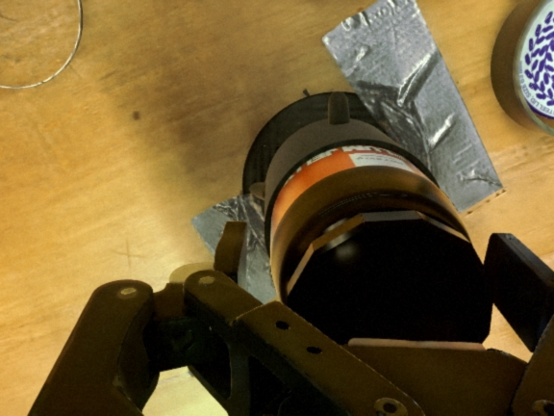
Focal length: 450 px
* **the surface at <480, 12> ↔ the surface at <551, 223> distance:** 13 cm
* **less depth (the thin ring at <80, 25> vs the surface at <12, 310>):** the thin ring at <80, 25>
* **farther one between the surface at <480, 12> and the surface at <551, 223>:** the surface at <551, 223>
* **the surface at <486, 342> camera distance:** 29 cm
* **the surface at <21, 320> observed depth:** 29 cm
